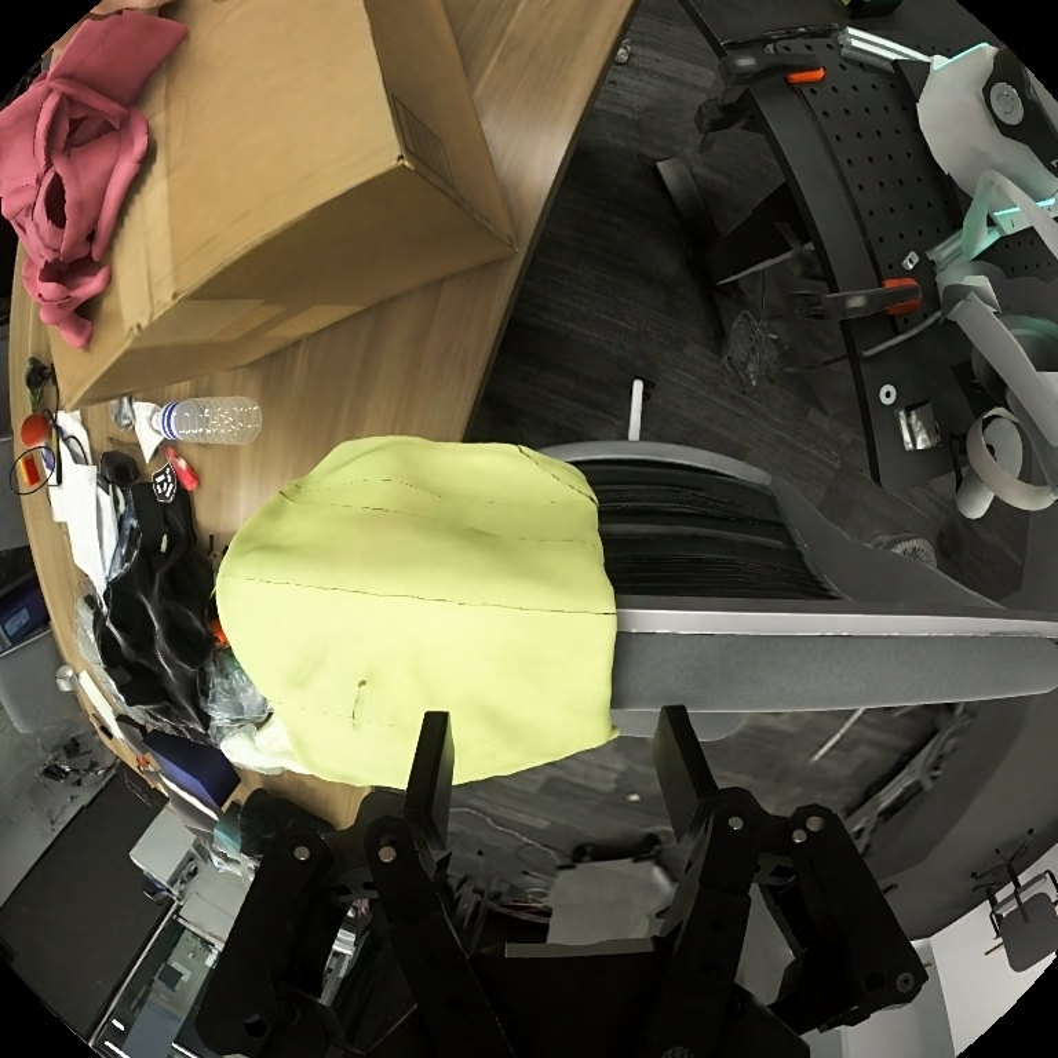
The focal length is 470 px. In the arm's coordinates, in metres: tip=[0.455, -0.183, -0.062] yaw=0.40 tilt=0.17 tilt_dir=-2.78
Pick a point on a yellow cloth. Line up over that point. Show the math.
Yellow cloth: at (368, 634)
Spot straight below the gripper: (559, 702)
Error right in the picture ≈ -0.066 m
Error up in the picture ≈ 0.014 m
Picture right, in the arm's axes = (cos(yaw), sin(yaw)) = (cos(0.40), sin(0.40)) = (0.921, 0.389)
Picture up, in the arm's axes = (-sin(yaw), cos(yaw)) = (-0.389, 0.921)
Move = error right × picture right + error up × picture up = -0.066 × (0.921, 0.389) + 0.014 × (-0.389, 0.921) = (-0.066, -0.013) m
Goal = tip + move = (0.455, -0.183) + (-0.066, -0.013) = (0.389, -0.196) m
Distance to move = √((-0.066)² + (-0.013)²) = 0.067 m
Lined up before the move (within 0.02 m)? 0.067 ≥ 0.02, so no
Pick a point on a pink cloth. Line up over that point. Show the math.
Pink cloth: at (72, 266)
Spot straight below the gripper: (559, 702)
Error right in the picture ≈ -0.368 m
Error up in the picture ≈ 0.213 m
Picture right, in the arm's axes = (cos(yaw), sin(yaw)) = (cos(0.40), sin(0.40)) = (0.921, 0.389)
Picture up, in the arm's axes = (-sin(yaw), cos(yaw)) = (-0.389, 0.921)
Move = error right × picture right + error up × picture up = -0.368 × (0.921, 0.389) + 0.213 × (-0.389, 0.921) = (-0.422, 0.053) m
Goal = tip + move = (0.455, -0.183) + (-0.422, 0.053) = (0.033, -0.130) m
Distance to move = √((-0.422)² + 0.053²) = 0.425 m
Lined up before the move (within 0.02 m)? 0.425 ≥ 0.02, so no
